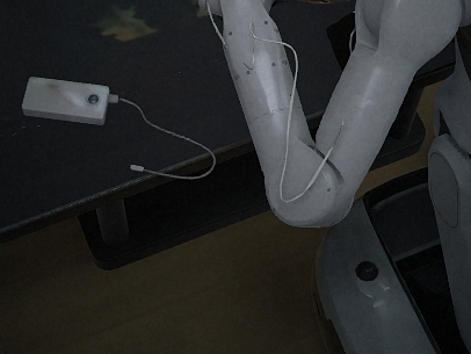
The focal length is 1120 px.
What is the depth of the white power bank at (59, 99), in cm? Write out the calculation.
Actual span ≈ 15.3 cm
Edges: (24, 95), (107, 106)
Span in the image = √((107 - 24)² + (106 - 95)²) = 84 px
Distance from the camera = focal length · actual span / span in the image = 1120 · 15.3 / 84 = 204.0 cm
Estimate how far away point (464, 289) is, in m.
2.065
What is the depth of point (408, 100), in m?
2.621
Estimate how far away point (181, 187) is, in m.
2.724
